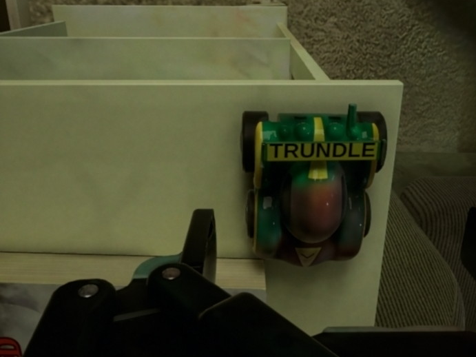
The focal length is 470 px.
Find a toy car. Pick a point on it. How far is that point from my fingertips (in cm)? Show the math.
Where the fingertips would meet: at (335, 215), depth ≈ 17.1 cm
Toy car: at (324, 165), depth ≈ 19.5 cm
Forward = object depth - fingertip depth = 19.5 - 17.1 = 2.4 cm
Right of the fingertips ≈ -0.1 cm
Down from the fingertips ≈ -2.0 cm
Straight-line distance = sqrt(forward^2 + right^2 + down^2) = sqrt(2.4^2 + (-0.1)^2 + (-2.0)^2) = 3.1 cm
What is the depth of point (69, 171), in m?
0.24
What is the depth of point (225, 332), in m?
0.09
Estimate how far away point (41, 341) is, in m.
0.09
